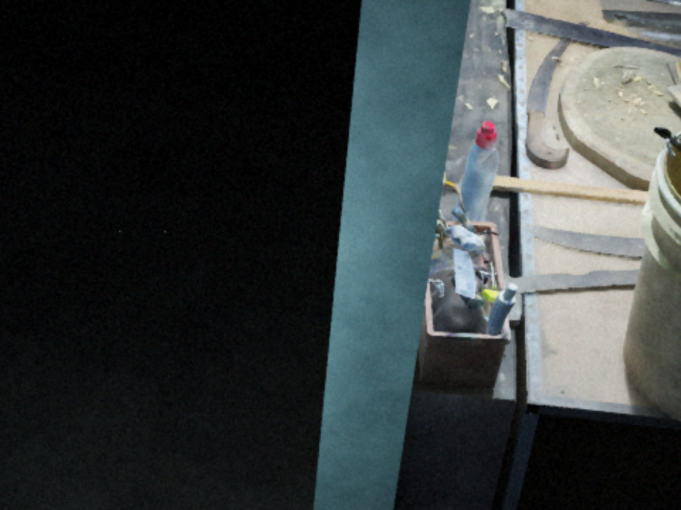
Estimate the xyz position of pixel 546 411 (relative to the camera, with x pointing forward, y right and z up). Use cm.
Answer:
(215.5, 30.7, -23.4)

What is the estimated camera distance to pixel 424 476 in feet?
7.517

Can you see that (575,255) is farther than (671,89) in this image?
No

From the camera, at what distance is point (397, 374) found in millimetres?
1988

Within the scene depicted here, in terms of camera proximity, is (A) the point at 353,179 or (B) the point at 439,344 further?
(B) the point at 439,344

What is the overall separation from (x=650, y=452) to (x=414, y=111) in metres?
0.784

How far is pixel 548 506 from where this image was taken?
90.45 inches

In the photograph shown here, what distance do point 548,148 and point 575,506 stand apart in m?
0.665

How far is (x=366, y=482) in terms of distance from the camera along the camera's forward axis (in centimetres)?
214.1

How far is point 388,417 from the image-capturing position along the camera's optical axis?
6.711 ft

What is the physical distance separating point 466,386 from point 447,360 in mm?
62

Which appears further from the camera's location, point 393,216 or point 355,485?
point 355,485

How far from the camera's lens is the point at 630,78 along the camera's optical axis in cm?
275.1

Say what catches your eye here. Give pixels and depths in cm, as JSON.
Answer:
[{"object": "pruning saw", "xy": [535, 140], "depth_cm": 261.1}, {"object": "long wooden stick", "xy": [589, 190], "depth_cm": 252.7}]

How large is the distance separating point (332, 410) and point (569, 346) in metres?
0.426

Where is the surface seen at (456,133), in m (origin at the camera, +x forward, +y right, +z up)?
(2.665, 0.213, 0.224)

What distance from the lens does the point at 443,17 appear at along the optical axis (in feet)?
5.293

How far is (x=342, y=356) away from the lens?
1.972 metres
